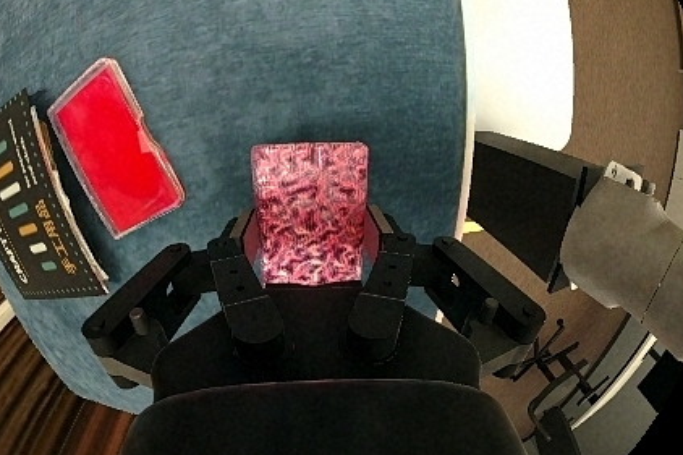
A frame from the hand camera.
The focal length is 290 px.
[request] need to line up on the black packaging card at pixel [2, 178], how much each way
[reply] Shift it 0.286 m to the left and 0.027 m up.
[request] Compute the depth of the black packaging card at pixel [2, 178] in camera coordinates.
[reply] Close to 0.155 m.
